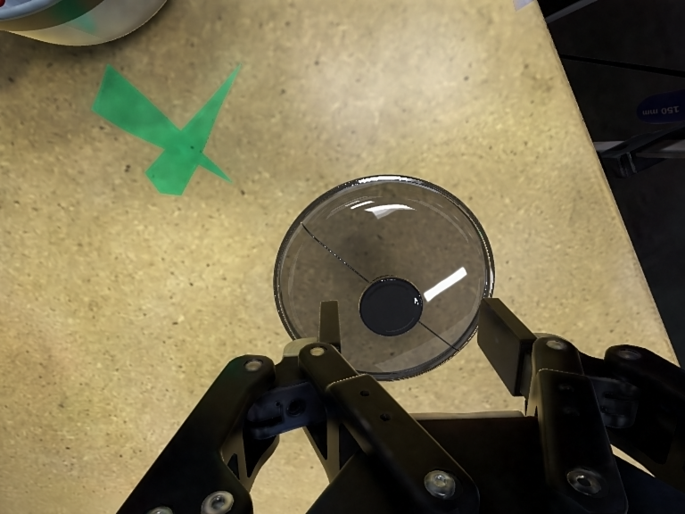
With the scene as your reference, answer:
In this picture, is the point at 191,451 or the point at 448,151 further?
the point at 448,151

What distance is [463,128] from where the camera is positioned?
20.5 cm

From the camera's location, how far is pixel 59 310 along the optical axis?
231 millimetres

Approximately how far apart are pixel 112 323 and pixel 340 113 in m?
0.175

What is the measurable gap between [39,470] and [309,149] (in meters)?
0.274

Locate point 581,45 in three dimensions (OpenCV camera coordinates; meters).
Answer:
(0.507, -0.450, 0.856)

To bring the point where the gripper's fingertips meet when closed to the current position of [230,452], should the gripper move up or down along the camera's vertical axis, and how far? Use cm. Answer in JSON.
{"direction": "down", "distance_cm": 1.9}

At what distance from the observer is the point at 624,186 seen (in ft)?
3.117

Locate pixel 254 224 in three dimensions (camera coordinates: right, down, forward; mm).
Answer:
(-48, -18, 218)

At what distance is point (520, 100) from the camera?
202mm

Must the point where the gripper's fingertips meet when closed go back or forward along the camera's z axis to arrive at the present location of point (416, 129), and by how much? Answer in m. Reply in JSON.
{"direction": "forward", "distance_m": 0.033}

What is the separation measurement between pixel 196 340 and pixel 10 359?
0.367 feet

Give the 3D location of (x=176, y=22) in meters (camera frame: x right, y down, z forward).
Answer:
(-0.078, -0.109, 0.188)

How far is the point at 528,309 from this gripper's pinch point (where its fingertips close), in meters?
0.105

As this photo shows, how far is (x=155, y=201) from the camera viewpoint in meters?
0.213

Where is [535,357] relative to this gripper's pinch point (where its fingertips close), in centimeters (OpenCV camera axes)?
(2.9, 0.4, -5.5)

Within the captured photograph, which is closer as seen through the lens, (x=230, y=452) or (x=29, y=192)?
(x=230, y=452)

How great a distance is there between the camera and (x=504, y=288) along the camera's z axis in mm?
233

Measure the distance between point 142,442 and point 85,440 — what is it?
36mm

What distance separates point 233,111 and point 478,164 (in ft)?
0.421

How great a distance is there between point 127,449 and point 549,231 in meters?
0.292

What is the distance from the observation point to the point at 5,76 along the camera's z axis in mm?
193

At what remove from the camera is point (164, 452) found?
0.271ft

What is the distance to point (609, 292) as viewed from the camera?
0.770ft

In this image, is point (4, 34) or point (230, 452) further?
point (4, 34)

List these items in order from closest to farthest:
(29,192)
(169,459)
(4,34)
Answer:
1. (169,459)
2. (4,34)
3. (29,192)

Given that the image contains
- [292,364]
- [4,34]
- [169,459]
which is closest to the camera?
[169,459]
